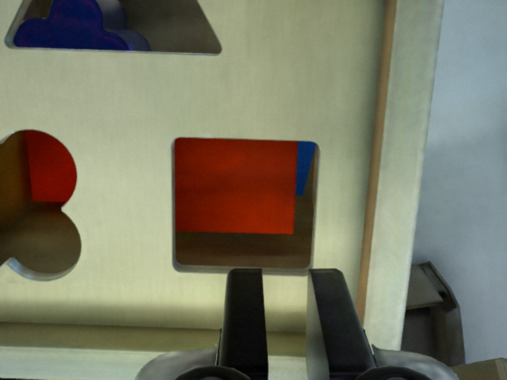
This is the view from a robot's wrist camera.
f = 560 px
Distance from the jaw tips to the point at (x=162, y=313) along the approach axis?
0.03 meters
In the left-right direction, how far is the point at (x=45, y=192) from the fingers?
0.09 meters to the left
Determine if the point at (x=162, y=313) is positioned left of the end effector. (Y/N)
Y
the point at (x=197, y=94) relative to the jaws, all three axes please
0.02 meters to the left, 0.04 meters up, 0.03 meters forward
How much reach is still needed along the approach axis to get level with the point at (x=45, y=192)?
0.12 meters
